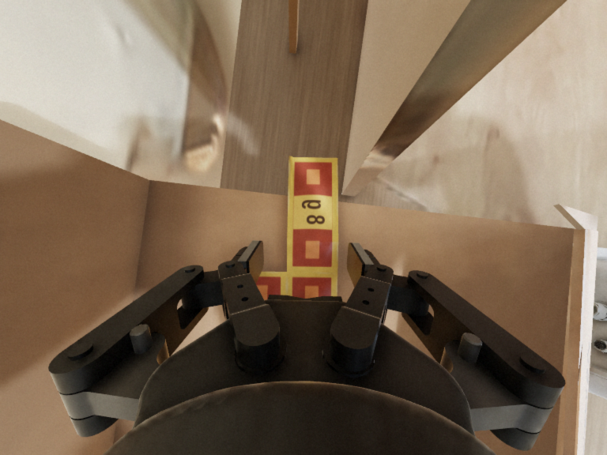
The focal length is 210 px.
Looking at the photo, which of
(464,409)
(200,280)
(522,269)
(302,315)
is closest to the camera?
(464,409)

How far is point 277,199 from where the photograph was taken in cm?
17.1

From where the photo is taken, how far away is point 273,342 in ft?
0.179

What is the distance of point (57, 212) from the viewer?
10.7cm

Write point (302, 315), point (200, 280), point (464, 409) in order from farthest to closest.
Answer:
point (200, 280), point (302, 315), point (464, 409)

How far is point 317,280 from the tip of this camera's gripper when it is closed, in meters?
0.025

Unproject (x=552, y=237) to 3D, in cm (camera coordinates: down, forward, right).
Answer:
(0.8, 16.9, 20.5)

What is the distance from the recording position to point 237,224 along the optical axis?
17.1cm

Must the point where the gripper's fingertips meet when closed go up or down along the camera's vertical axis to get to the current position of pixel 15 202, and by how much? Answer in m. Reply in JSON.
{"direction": "up", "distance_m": 0.031}

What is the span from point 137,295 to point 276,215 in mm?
133

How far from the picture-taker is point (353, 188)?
0.291 m

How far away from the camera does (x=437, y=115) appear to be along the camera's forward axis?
10.3 centimetres

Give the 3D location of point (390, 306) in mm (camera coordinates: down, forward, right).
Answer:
(40, 106, 44)

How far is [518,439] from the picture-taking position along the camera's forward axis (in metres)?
0.057

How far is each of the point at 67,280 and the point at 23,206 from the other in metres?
0.046

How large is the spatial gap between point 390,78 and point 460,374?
0.496ft

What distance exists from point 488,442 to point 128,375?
266mm

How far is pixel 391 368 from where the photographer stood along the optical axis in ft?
0.184

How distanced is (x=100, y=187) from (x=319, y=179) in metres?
0.145

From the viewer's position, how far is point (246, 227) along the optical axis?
171mm

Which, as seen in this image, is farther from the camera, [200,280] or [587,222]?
[587,222]

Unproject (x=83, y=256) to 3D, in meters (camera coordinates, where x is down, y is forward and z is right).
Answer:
(0.017, 0.124, -0.132)

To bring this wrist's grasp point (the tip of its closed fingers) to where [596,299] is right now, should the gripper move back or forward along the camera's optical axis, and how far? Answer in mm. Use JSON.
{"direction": "forward", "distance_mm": 131}

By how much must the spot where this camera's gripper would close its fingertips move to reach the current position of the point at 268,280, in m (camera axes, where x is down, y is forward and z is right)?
(0.022, 0.010, -0.029)

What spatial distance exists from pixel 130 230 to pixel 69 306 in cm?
5.8

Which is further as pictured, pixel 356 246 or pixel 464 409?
pixel 356 246
